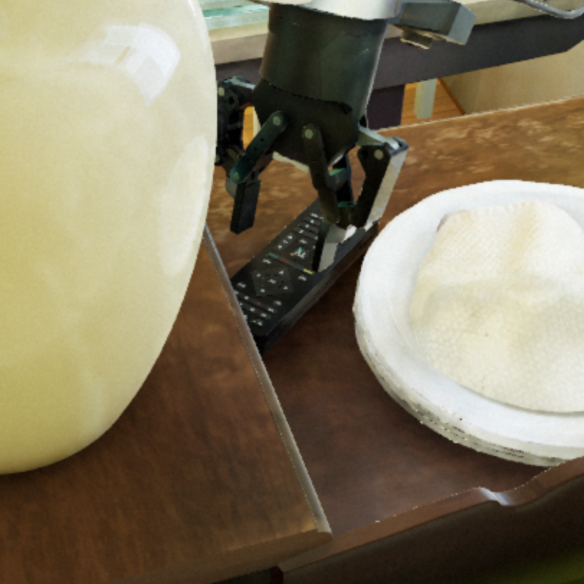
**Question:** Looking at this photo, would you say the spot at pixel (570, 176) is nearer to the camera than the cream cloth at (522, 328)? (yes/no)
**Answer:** No

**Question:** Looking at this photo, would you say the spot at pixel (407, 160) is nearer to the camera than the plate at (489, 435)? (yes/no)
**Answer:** No

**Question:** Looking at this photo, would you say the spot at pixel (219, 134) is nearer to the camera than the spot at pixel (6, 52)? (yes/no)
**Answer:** No

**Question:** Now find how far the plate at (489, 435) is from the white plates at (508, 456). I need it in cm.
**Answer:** About 1.9 cm apart.

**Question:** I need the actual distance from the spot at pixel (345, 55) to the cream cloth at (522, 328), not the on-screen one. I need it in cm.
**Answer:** It comes to 19.9 cm.

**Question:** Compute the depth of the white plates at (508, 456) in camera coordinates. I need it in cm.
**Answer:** I'd estimate 62.5 cm.

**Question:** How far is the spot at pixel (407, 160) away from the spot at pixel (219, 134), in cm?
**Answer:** It's about 23.2 cm.

